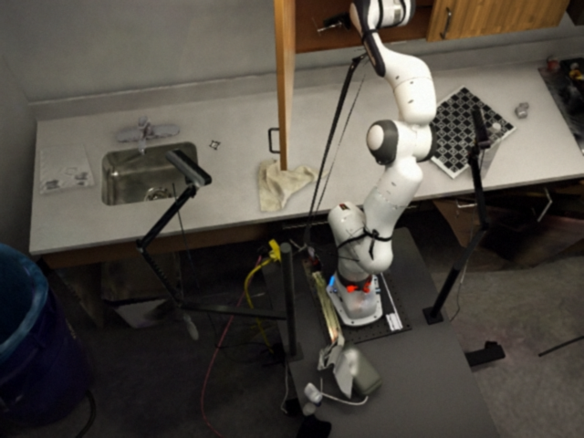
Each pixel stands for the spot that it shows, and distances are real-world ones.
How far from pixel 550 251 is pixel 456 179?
0.924 metres

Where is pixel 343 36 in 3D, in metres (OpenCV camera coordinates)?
(0.172, -0.607, 2.002)

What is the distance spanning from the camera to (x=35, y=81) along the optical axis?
7.634 ft

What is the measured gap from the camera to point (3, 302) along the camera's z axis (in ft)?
8.287

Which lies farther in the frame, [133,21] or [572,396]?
[572,396]

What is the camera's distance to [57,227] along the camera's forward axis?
222.2 cm

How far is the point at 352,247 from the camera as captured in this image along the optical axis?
176.5cm

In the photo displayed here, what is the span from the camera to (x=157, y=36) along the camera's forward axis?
224.1 centimetres

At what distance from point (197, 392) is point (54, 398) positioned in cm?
61.7

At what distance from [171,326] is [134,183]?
0.798m

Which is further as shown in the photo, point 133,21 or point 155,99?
point 155,99

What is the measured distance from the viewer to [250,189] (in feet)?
7.563

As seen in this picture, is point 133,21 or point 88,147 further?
point 88,147

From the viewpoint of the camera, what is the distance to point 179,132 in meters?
2.455

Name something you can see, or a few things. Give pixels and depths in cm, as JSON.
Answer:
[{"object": "wooden cabinet door", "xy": [282, 17], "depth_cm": 127.0}, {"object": "paper", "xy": [76, 171], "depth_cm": 235.4}, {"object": "white rounded block", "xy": [315, 393], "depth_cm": 182.2}, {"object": "grey-green rounded case", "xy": [364, 382], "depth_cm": 189.4}, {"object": "cream cloth", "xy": [273, 201], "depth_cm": 227.0}, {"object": "faucet", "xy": [161, 129], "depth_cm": 244.2}]

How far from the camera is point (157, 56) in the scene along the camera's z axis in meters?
2.318

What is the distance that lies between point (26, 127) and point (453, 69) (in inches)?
71.96

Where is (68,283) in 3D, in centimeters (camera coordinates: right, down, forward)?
(-92.6, 26.7, 249.1)
